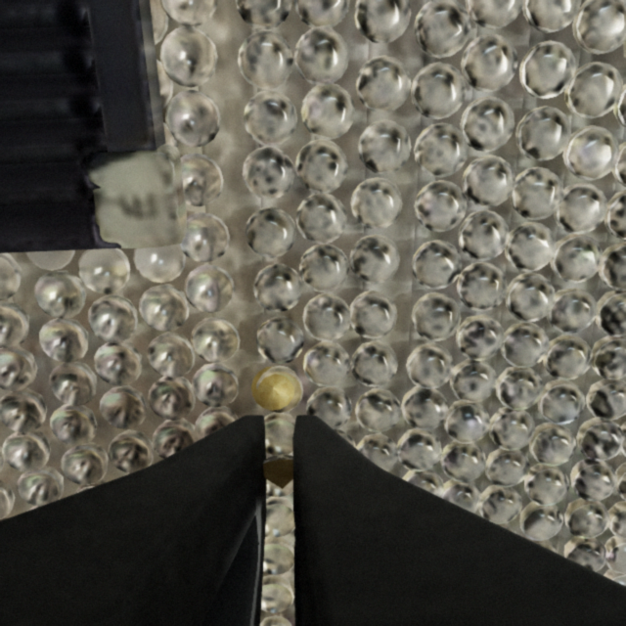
Operator: Work out whether the tiny gold cone near [278, 386] or the point at [345, 451] is the more distant one. Tell me briefly.
Robot: The farther one is the tiny gold cone near [278, 386].
Operator: How far does the tiny gold cone near [278, 386] sit from the point at [433, 520], in cm? Tell me briefly.
Robot: That's roughly 5.6 cm.
Operator: Which lies at a shorter distance from the camera: the point at [433, 520] or the point at [161, 160]? Tell me briefly.
Robot: The point at [433, 520] is closer to the camera.
Operator: How far from the camera would you say the point at [231, 554] is, in cm? Tell me briefly.
Robot: It's about 6.3 cm away.
Operator: Estimate the real-world distance between the point at [161, 160] and the point at [327, 380]. I need it in cm. Tell me briefly.
Robot: Approximately 3.7 cm.
Operator: Checking: how far is the point at [310, 127] from my camera right now, in cm? Tell me briefly.
Robot: Close to 8.6 cm.
Operator: how far away is the point at [137, 343] from the camera in this shot
I need it in cm. Tell me briefly.
Robot: About 10.1 cm.
Operator: Find the depth of the point at [327, 380]. I need it in cm. Tell me briefly.
Robot: It's 9.8 cm away.
